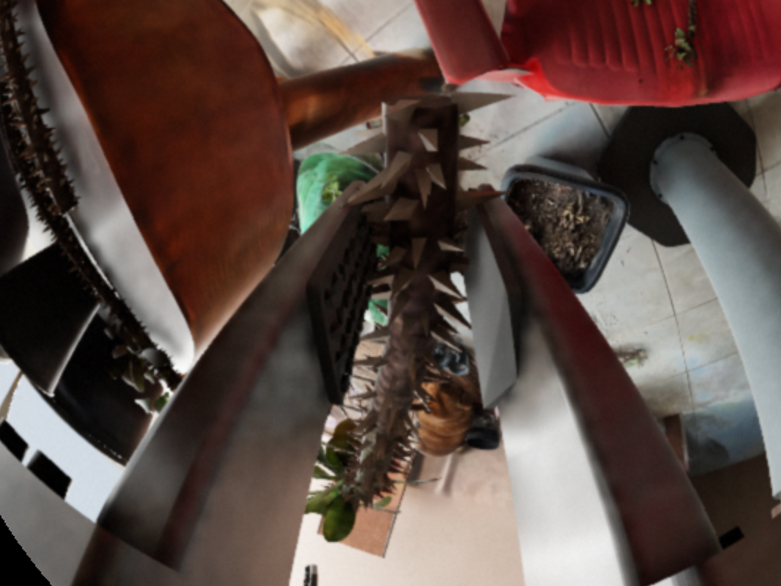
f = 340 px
How far off are the gripper fingertips from the red plastic chair seen at (x=562, y=52)? Reply in plain English. -> Distance from the fingertips to the red plastic chair seen at (x=562, y=52): 40.0 centimetres.
